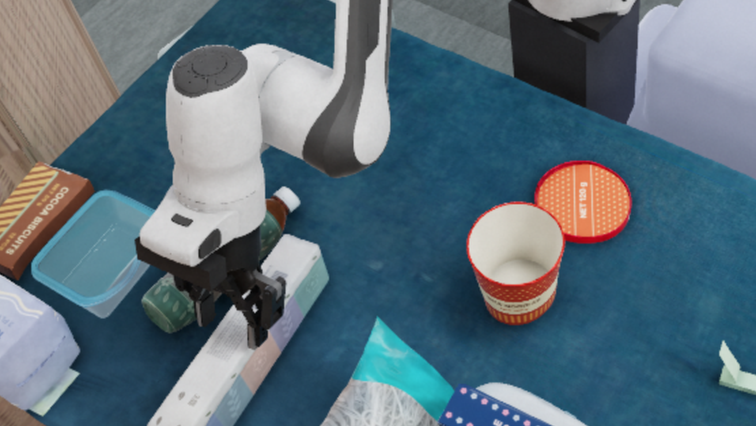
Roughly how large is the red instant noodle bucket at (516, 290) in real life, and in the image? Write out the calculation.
Physical span ≈ 14.1 cm
Edge pixels: (501, 204), (541, 315)
Span in the image = sqrt((541 - 501)^2 + (315 - 204)^2) = 118 px
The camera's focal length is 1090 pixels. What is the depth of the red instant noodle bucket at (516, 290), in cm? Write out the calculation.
Depth = focal length * physical span / span in the image = 1090 * 14.1 / 118 = 130.2 cm
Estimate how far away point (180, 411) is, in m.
1.17
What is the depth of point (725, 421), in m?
1.20
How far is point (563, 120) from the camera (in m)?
1.47
